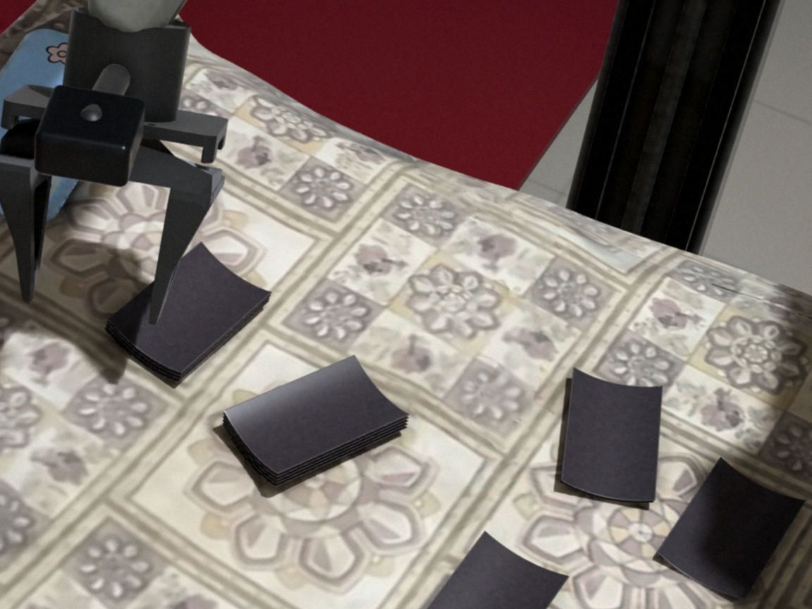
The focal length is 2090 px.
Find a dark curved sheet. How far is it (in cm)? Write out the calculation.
Position in the image: (605, 429)
Opposite edges: (566, 430), (658, 440)
Size in pixels = √((658 - 566)² + (440 - 430)²) = 93 px
Real size ≈ 4.9 cm
Distance = focal length × real size / size in pixels = 2090 × 4.9 / 93 = 110.1 cm
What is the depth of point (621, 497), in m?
1.058
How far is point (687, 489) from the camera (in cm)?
107.4
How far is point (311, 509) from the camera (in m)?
1.034
